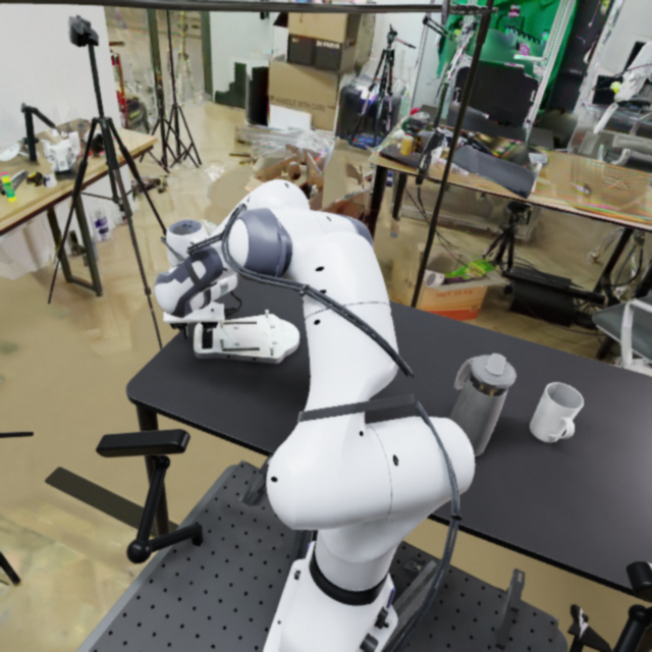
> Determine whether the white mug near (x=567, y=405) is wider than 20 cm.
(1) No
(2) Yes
(1) No
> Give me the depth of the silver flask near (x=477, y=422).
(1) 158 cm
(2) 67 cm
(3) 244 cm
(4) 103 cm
(4) 103 cm
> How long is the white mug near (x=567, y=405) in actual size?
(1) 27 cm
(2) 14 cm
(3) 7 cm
(2) 14 cm
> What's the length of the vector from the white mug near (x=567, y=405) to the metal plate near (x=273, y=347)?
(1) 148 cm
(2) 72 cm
(2) 72 cm
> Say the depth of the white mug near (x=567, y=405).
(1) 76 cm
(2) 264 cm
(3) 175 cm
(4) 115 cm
(4) 115 cm
